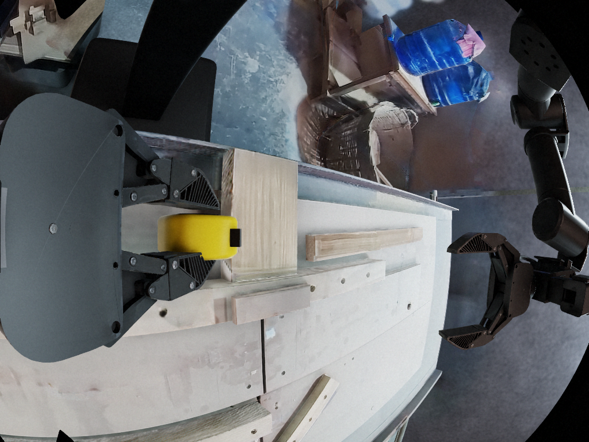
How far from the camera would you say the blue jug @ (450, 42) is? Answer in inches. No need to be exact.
The camera is 33 inches from the blue jug @ (450, 42).
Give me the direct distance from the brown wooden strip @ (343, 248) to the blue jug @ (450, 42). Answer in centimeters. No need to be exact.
Roughly 123 centimeters.
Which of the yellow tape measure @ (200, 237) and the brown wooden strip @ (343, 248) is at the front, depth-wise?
The yellow tape measure is closer to the camera.
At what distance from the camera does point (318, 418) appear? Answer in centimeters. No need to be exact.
37 centimeters or so.
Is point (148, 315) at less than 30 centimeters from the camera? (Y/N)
Y
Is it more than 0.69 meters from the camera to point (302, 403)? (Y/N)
N
